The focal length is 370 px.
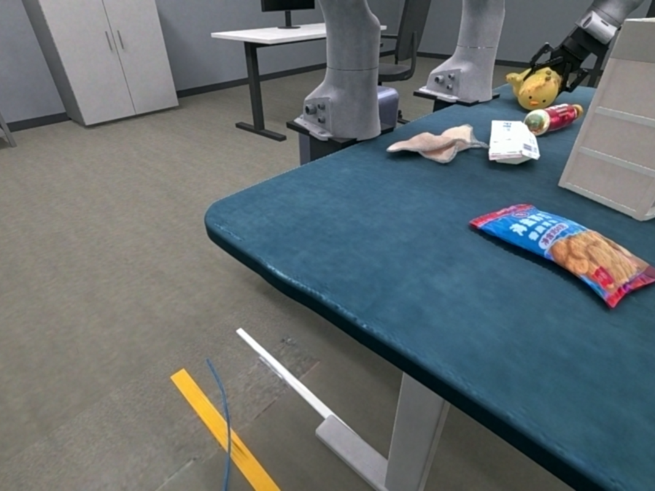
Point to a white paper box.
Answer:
(523, 144)

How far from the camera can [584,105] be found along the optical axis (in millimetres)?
1072

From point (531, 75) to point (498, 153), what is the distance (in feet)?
1.565

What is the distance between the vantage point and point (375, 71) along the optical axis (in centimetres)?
77.6

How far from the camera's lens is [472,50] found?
102.7 cm

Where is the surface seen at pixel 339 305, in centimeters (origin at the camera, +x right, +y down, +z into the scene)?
(1.3, 6.5, 40.1)

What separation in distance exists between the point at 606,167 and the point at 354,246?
41.5 cm

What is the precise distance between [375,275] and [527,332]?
0.167 metres

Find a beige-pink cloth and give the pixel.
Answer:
[461,137]

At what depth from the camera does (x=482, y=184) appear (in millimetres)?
644

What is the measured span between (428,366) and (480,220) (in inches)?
10.70

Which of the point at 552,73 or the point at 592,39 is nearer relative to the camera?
the point at 592,39

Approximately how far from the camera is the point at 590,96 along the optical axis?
3.812ft

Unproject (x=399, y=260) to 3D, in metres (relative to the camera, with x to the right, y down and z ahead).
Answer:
(0.091, 0.019, 0.466)

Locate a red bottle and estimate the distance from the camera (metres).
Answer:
[538,122], 0.836 metres

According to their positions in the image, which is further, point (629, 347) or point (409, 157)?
point (409, 157)

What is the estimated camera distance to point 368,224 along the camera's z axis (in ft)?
1.765

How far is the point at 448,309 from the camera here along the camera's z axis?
394mm

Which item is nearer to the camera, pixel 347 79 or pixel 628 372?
pixel 628 372

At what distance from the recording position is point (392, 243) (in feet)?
1.632
